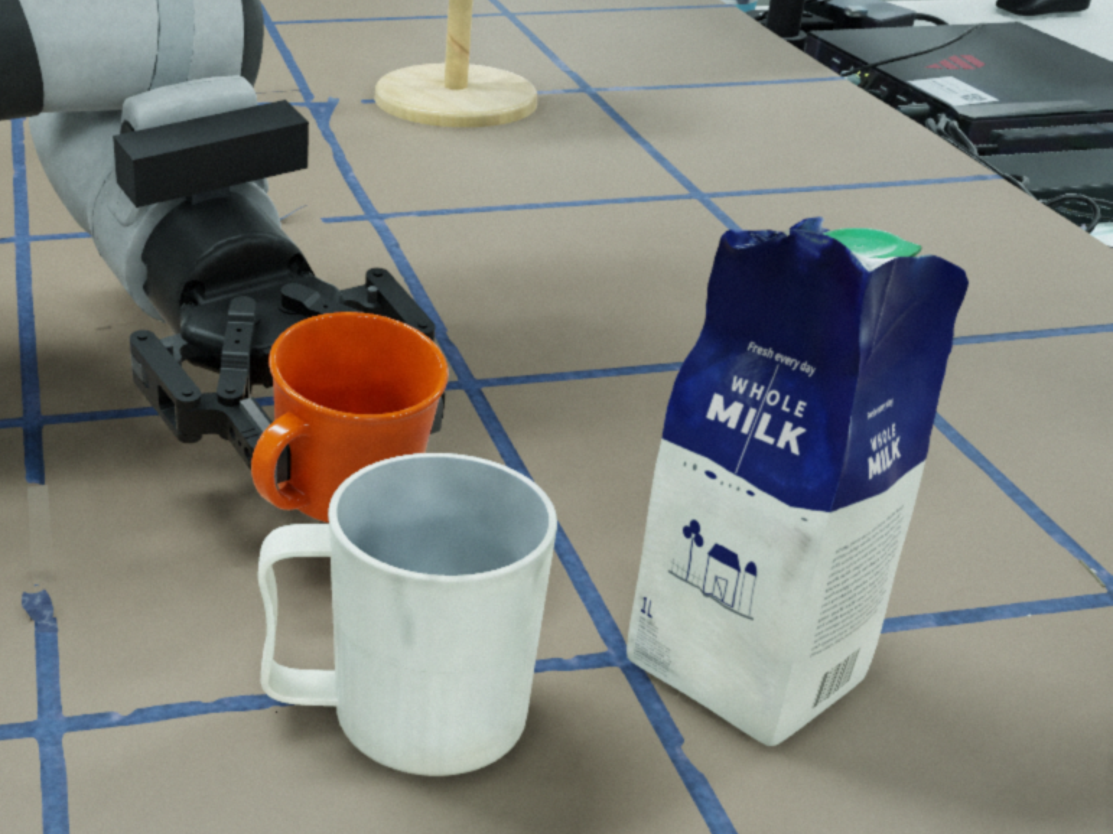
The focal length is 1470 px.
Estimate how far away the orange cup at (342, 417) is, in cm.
65.9
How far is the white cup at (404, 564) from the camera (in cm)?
56.2
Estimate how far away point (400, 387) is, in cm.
66.7
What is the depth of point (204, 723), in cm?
58.0
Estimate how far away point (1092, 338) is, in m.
0.883
